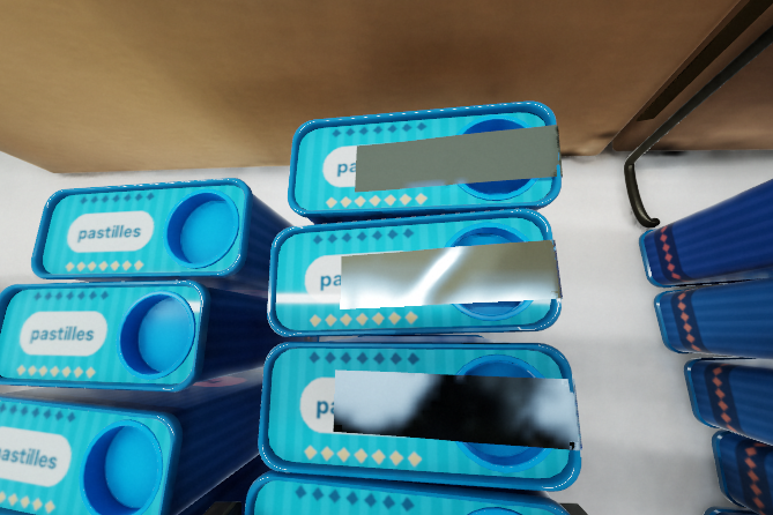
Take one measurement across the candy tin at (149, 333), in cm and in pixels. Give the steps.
Actual size ≈ 3.4 cm
Endpoints: (149, 280), (149, 391)
Apparent size = 391 - 280 = 111 px
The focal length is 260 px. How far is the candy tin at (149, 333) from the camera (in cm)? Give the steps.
Distance from the camera = focal length × actual size / apparent size = 260 × 3.4 / 111 = 8.0 cm
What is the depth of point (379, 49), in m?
0.105
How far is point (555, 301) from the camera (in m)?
0.067
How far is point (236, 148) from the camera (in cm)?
17.0
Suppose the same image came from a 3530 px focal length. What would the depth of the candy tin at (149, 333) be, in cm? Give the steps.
Distance from the camera = focal length × actual size / apparent size = 3530 × 3.4 / 111 = 108.1 cm
